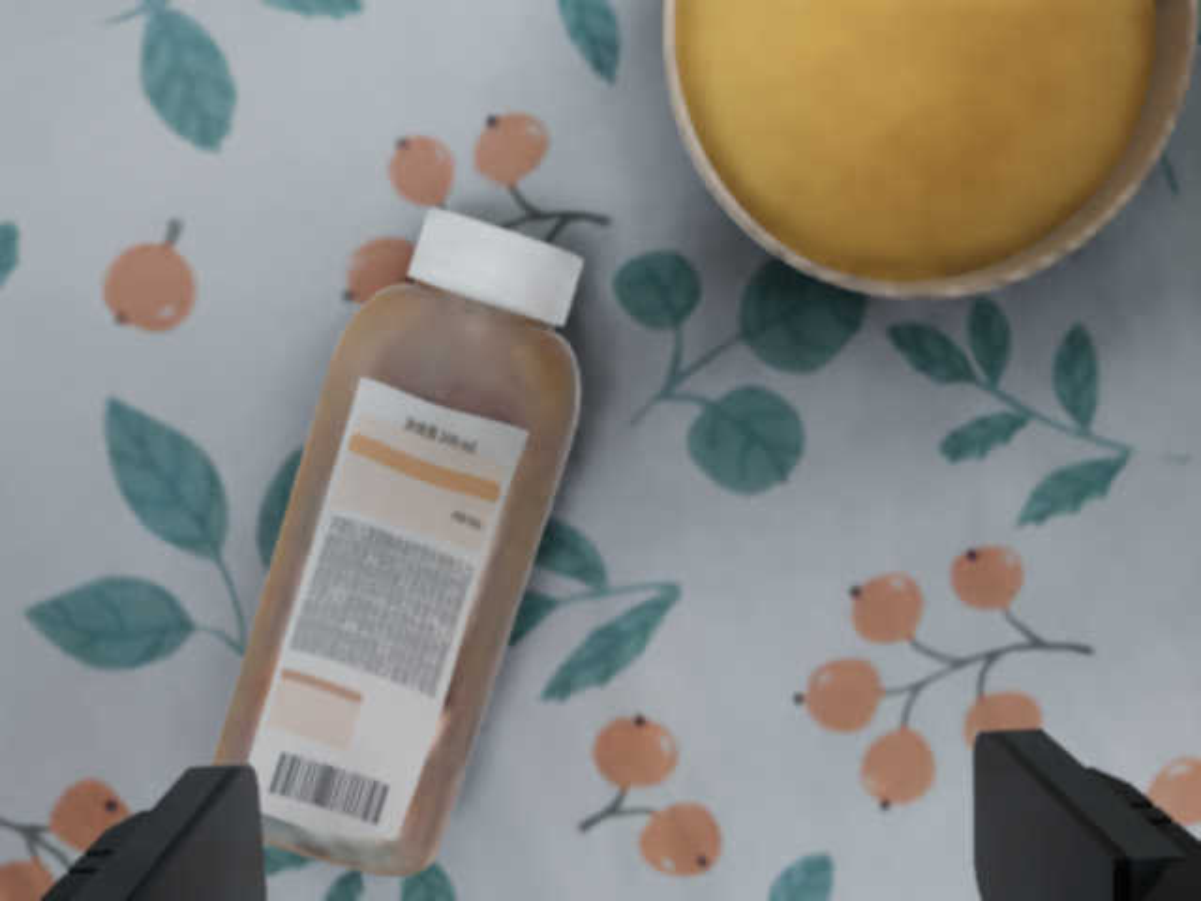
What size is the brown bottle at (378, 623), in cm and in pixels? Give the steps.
Actual size ≈ 14.5 cm
Endpoints: (304, 855), (483, 302)
Size in pixels = √((483 - 304)² + (855 - 302)²) = 581 px
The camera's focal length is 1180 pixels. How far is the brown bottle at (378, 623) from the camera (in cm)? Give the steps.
Depth = focal length · actual size / size in pixels = 1180 · 14.5 / 581 = 29.4 cm
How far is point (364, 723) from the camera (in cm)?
29.1
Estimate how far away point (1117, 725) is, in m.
0.335
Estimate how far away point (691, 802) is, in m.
0.336
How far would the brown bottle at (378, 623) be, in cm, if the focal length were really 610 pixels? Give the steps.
Depth = focal length · actual size / size in pixels = 610 · 14.5 / 581 = 15.2 cm
